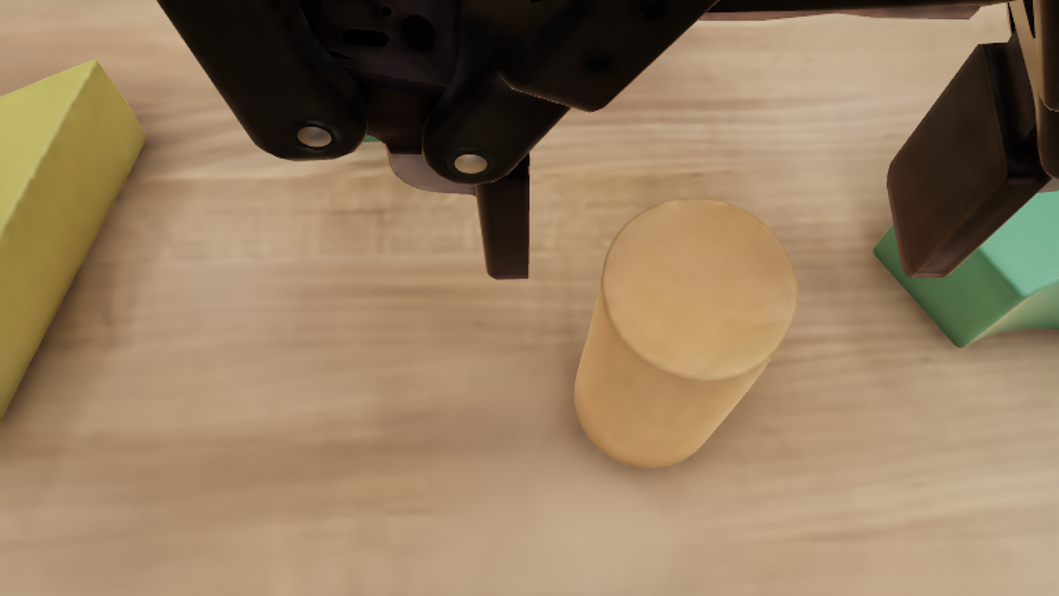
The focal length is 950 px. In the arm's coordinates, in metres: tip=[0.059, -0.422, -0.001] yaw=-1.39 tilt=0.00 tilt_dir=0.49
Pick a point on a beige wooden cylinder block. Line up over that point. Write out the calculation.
Beige wooden cylinder block: at (710, 287)
Going straight down, the gripper lands at: (694, 270)
Error right in the picture ~ 0.003 m
Error up in the picture ~ -0.004 m
Picture right, in the arm's axes = (cos(yaw), sin(yaw)) = (cos(-1.39), sin(-1.39)) = (0.180, -0.984)
Picture up, in the arm's axes = (-sin(yaw), cos(yaw)) = (0.984, 0.180)
Move = error right * picture right + error up * picture up = 0.003 * (0.180, -0.984) + (-0.004) * (0.984, 0.180) = (-0.003, -0.004) m
Goal = tip + move = (0.059, -0.422) + (-0.003, -0.004) = (0.056, -0.426) m
Length of the move = sqrt((-0.003)**2 + (-0.004)**2) = 0.005 m
Lined up already (within 0.02 m)? 0.005 < 0.02, so yes
